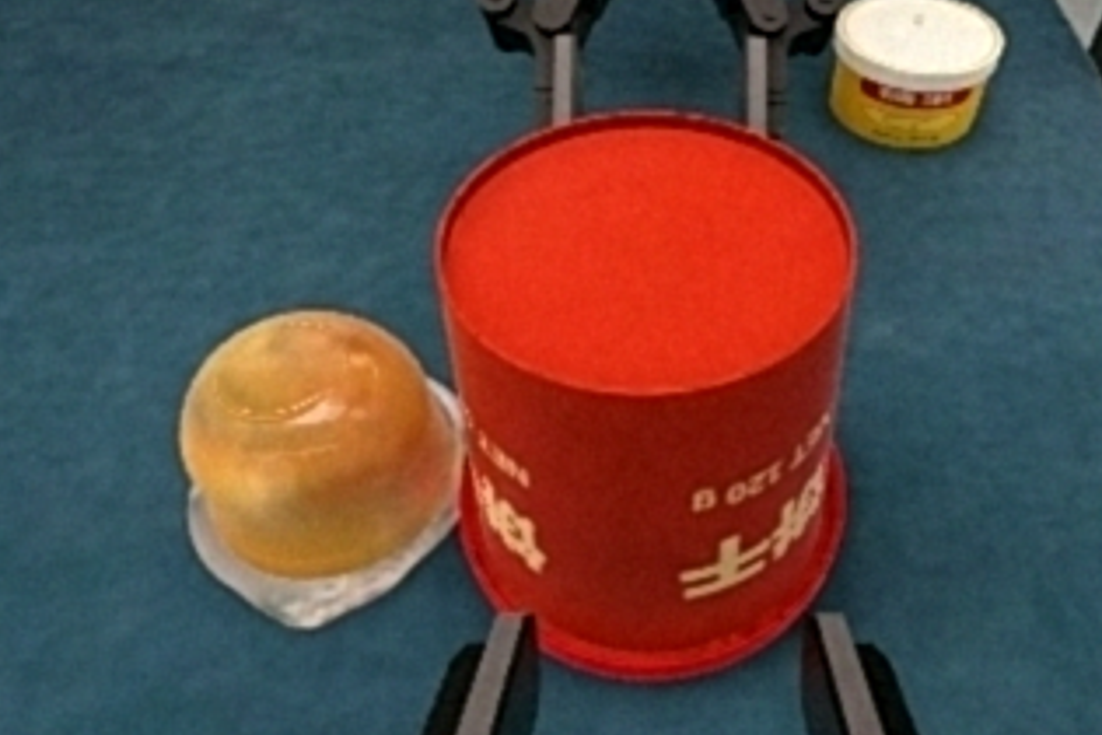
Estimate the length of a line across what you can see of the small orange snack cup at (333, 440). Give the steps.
Real size ≈ 8.9 cm
Opposite edges: (208, 566), (416, 358)
Apparent size = sqrt((416 - 208)^2 + (566 - 358)^2) = 294 px
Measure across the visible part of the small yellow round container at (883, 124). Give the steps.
Real size ≈ 6.7 cm
Opposite edges: (830, 98), (972, 118)
Apparent size = sqrt((972 - 830)^2 + (118 - 98)^2) = 143 px
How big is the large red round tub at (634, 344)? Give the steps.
Real size ≈ 14.5 cm
Opposite edges: (647, 112), (647, 660)
Apparent size = 660 - 112 = 548 px
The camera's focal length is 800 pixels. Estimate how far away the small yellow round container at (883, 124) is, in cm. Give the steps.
Depth = focal length * real size / apparent size = 800 * 6.7 / 143 = 37.5 cm
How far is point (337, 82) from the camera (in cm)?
41.3
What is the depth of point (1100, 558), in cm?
24.7
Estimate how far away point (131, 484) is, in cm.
26.1
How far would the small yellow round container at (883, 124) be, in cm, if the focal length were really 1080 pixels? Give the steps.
Depth = focal length * real size / apparent size = 1080 * 6.7 / 143 = 50.6 cm
